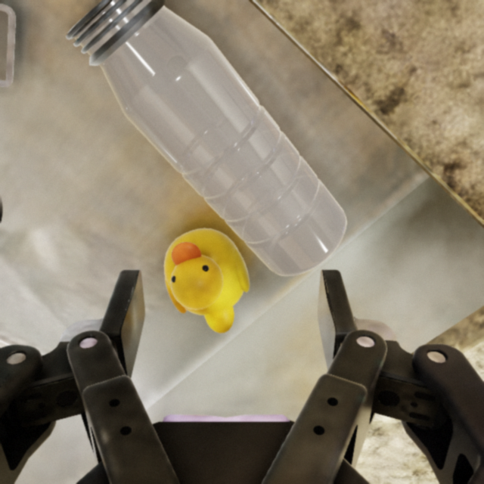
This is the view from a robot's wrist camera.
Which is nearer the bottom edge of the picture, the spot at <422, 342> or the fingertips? The spot at <422, 342>
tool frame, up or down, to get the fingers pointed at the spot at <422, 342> Down
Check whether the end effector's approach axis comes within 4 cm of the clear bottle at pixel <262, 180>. Yes
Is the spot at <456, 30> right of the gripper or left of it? Right
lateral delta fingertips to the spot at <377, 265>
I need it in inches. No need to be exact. Right 4 in
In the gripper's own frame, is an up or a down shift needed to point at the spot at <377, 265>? Down
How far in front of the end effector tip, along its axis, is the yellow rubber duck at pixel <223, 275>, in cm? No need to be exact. 16 cm
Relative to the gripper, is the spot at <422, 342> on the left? No
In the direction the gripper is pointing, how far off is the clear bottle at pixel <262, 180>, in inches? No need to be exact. 5 in
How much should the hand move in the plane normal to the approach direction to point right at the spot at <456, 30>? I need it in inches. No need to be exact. Right 3 in and up 3 in
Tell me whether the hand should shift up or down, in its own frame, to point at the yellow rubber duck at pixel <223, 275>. Down
